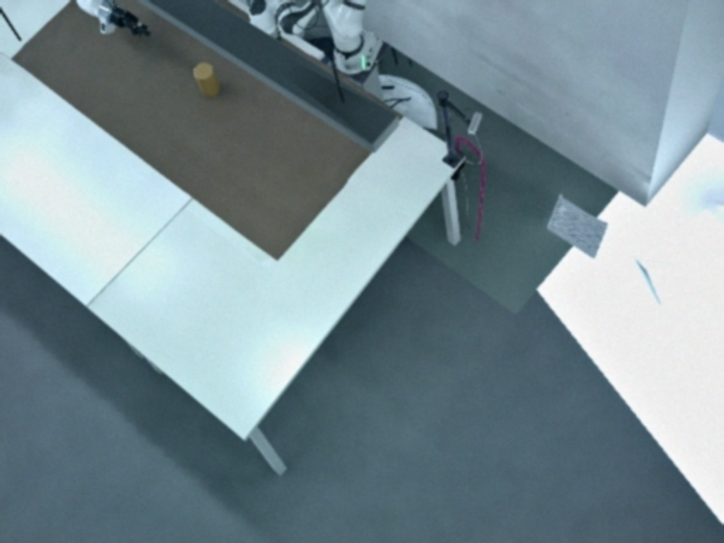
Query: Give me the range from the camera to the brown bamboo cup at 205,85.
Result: Roughly 487 cm
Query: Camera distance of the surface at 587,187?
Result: Roughly 538 cm
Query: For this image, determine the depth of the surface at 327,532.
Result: Roughly 488 cm
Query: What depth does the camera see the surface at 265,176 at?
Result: Roughly 475 cm
